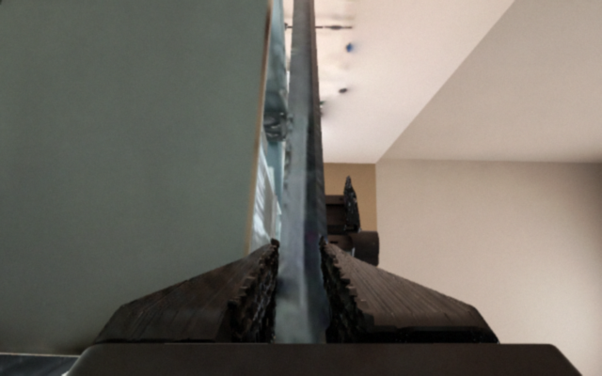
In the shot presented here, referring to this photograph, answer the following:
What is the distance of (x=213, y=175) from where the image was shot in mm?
159

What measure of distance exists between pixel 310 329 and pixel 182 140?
0.114m

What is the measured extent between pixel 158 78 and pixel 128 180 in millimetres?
59

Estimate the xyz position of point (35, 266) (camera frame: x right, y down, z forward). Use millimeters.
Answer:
(-123, 36, 148)

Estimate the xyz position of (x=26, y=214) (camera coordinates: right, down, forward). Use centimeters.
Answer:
(-13.3, 1.3, 15.5)

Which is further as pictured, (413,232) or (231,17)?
(413,232)

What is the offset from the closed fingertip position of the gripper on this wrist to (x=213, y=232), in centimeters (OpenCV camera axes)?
(-4.0, -0.6, 2.2)

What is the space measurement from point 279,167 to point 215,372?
46.8cm

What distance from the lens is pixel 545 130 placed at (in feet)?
4.551

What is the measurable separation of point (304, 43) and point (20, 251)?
0.200 metres

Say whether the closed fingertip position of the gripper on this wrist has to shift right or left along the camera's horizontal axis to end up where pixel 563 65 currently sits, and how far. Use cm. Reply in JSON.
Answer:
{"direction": "right", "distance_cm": 75.5}

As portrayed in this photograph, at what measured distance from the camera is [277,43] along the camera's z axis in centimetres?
31.4

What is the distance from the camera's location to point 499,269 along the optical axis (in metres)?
1.729

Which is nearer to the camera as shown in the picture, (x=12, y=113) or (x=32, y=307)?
(x=32, y=307)

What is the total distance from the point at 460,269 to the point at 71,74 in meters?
1.909

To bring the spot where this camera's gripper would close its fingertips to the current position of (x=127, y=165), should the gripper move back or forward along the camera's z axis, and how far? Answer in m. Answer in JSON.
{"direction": "forward", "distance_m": 0.032}

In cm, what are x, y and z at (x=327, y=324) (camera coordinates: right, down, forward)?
(0.8, 4.3, 10.1)

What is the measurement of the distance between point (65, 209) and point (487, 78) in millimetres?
1144

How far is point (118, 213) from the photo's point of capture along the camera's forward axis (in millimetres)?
153

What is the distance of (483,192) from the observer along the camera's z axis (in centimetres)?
181.2

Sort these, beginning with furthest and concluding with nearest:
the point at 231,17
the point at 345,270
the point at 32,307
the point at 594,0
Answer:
the point at 594,0 > the point at 231,17 > the point at 32,307 > the point at 345,270

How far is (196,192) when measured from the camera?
0.156m

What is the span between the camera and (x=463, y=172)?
1.835 meters

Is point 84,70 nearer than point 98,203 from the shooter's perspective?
No

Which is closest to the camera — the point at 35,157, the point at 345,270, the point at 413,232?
the point at 345,270

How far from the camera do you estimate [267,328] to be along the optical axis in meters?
0.100

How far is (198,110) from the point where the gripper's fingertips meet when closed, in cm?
9.6
